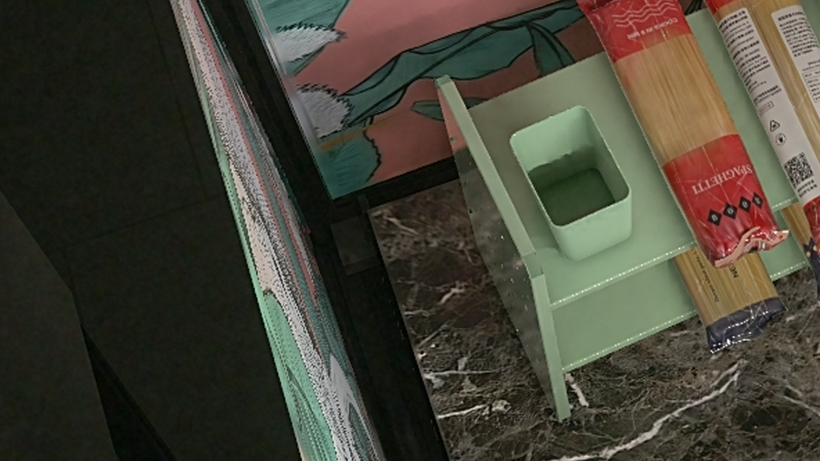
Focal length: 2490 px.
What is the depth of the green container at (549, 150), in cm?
212.2
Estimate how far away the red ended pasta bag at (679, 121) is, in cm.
206.6
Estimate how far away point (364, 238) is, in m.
2.398
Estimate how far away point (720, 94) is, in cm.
207.5
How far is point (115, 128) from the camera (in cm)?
328.8
